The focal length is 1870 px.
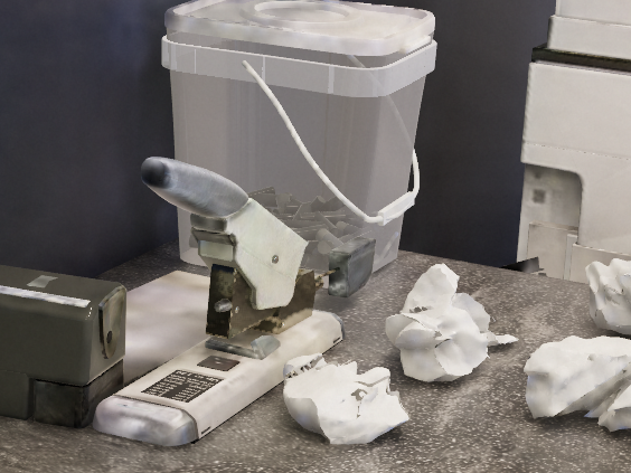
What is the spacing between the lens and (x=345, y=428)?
1430mm

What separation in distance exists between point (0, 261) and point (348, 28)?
1.307ft

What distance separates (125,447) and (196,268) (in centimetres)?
45.4

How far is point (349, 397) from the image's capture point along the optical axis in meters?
1.440

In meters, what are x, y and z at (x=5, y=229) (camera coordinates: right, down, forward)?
(-0.274, -0.006, 1.651)

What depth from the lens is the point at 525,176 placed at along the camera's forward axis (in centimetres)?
225.1

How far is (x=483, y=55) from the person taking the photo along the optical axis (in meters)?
2.694

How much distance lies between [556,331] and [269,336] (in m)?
0.308

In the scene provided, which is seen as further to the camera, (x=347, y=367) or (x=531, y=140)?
(x=531, y=140)

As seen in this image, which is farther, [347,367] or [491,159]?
[491,159]

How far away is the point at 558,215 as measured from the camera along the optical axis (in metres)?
2.244

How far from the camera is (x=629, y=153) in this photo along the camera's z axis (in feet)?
7.058

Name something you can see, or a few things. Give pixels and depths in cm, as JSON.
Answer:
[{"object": "stapler", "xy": [243, 361], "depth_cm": 153.0}, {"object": "crumpled white paper", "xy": [623, 393], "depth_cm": 145.7}]

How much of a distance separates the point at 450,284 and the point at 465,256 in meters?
1.181

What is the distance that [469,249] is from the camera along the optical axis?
2.776 m

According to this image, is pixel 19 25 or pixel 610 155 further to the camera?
pixel 610 155

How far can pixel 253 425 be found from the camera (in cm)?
146.4

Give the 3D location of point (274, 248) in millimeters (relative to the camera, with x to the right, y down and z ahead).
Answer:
(-34, 10, 1555)
